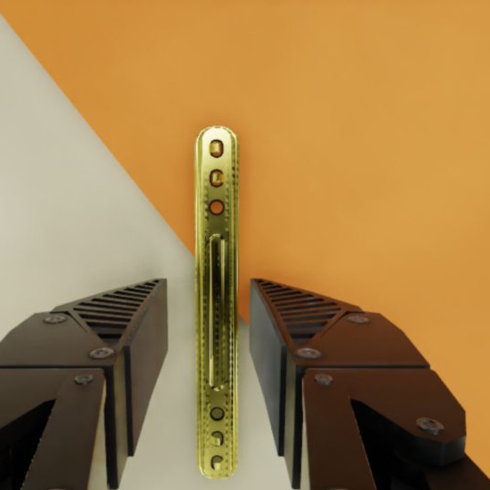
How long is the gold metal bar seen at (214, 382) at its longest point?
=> 136 mm
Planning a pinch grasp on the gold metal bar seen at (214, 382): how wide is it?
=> 16 mm
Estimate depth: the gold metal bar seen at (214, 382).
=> 157 mm
